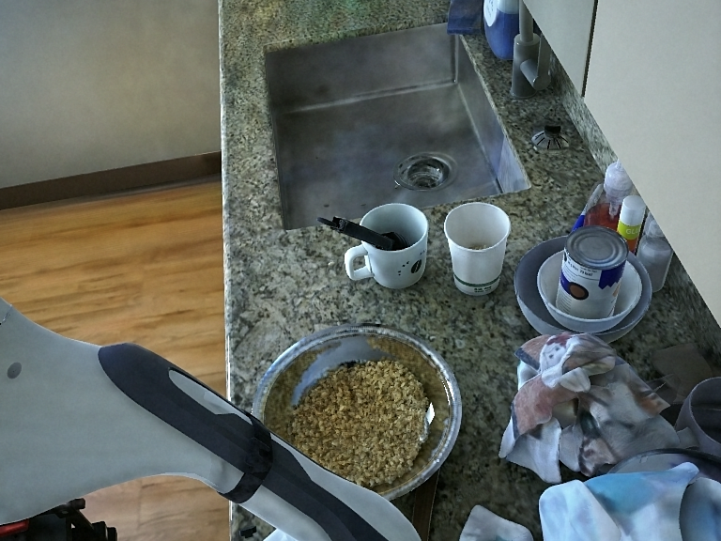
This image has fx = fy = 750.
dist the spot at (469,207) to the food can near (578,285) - 189 millimeters
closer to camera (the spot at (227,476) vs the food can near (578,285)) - the spot at (227,476)
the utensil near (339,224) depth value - 906 millimeters
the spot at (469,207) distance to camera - 1024 millimeters
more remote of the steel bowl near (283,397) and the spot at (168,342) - the spot at (168,342)
